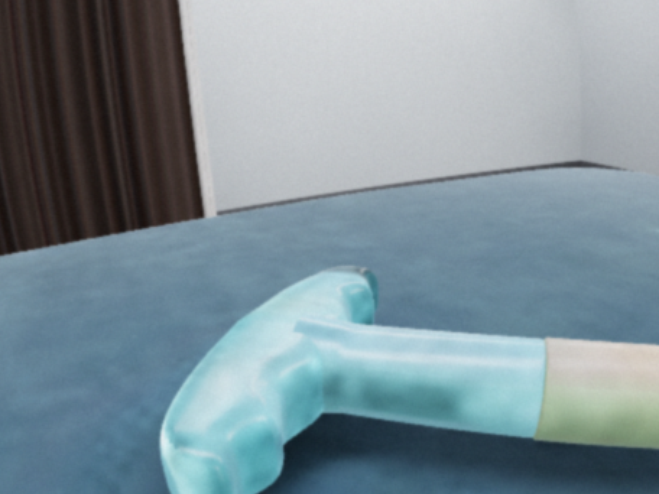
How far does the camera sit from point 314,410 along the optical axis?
8.4 cm

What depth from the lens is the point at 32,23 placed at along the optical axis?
73.4 cm

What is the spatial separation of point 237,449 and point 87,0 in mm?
942

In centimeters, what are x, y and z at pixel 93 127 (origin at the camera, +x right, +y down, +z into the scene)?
(-41.1, -21.6, 83.6)

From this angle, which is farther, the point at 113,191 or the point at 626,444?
the point at 113,191

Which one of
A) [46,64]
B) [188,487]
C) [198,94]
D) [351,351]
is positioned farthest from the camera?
[198,94]

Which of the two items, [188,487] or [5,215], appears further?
[5,215]

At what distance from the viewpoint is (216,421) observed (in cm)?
6.5

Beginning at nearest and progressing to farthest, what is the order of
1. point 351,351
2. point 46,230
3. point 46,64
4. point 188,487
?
point 188,487
point 351,351
point 46,64
point 46,230

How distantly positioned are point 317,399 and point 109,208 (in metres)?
0.897

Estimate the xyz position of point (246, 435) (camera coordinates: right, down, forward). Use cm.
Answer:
(-1.1, 2.5, 6.5)

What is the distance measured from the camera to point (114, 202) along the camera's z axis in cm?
88.9

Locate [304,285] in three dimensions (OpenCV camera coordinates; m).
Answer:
(-0.005, 0.008, 0.112)

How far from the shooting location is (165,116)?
0.903 meters

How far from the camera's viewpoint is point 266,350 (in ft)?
0.272

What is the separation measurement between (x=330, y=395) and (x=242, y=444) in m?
0.024

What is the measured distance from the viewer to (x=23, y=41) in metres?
0.735

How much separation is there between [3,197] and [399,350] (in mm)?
906

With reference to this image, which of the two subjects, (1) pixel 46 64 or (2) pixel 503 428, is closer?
(2) pixel 503 428

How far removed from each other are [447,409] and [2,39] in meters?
0.932

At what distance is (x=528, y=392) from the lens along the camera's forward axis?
7.4 centimetres

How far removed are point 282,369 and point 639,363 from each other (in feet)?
0.187

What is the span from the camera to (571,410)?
0.072 meters
